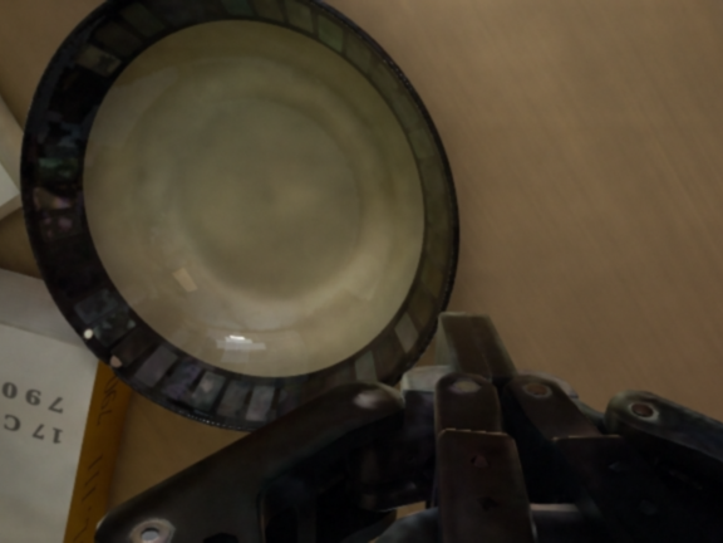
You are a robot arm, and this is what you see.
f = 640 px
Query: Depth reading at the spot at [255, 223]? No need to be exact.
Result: The depth is 33 centimeters.
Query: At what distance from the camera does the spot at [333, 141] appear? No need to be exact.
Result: Looks like 30 centimeters.
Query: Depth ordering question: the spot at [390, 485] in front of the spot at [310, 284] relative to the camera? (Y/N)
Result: Y
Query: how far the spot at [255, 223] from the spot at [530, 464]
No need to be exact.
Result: approx 24 centimeters
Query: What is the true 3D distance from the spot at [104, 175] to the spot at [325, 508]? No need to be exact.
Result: 25 centimeters or so.
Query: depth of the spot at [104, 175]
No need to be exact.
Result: About 32 centimeters.
